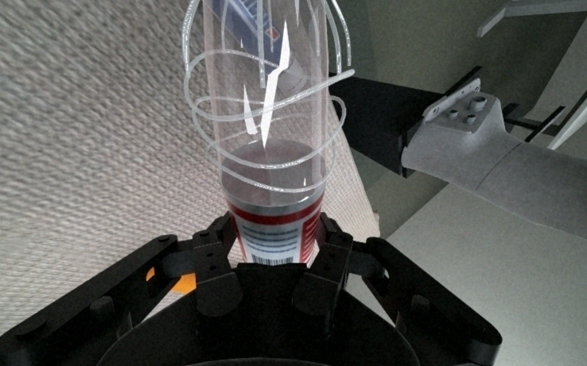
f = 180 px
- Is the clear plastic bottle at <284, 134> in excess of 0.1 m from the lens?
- No.
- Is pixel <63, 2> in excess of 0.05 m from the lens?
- Yes.
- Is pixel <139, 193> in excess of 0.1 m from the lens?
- Yes.
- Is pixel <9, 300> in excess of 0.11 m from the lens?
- Yes.
